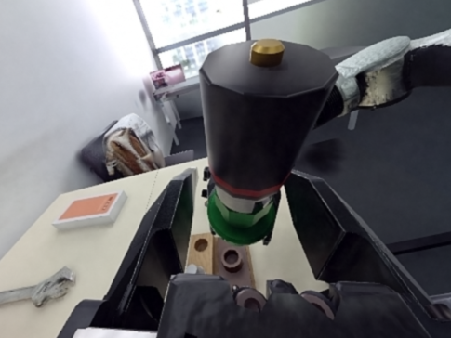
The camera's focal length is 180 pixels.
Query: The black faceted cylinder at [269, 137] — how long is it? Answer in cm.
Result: 5.1 centimeters.
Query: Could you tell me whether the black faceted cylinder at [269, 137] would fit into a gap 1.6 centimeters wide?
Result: Nope.
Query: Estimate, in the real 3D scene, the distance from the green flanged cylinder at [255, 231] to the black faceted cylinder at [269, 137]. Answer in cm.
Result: 7.7 centimeters.
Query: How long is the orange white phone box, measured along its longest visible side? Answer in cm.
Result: 18.9 centimeters.
